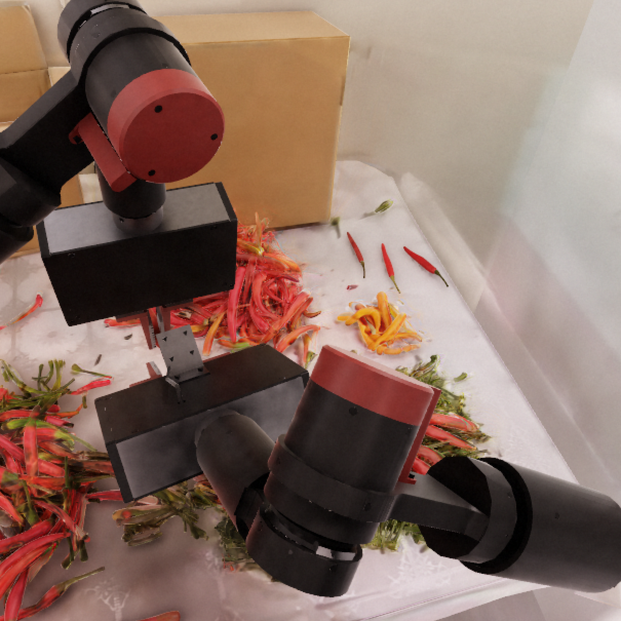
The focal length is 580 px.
<question>How far is point (68, 315) from the green stems at pixel (132, 527)?
Options: 20.5 cm | 44.3 cm | 9.5 cm | 4.4 cm</question>
<answer>20.5 cm</answer>
<question>Point (112, 440) and point (224, 235): which of them is farther from the lens?
Options: point (112, 440) | point (224, 235)</question>
<answer>point (224, 235)</answer>
<question>Can you tell me which is farther away, point (305, 312) or point (167, 288)?
Options: point (305, 312) | point (167, 288)</question>
<answer>point (305, 312)</answer>
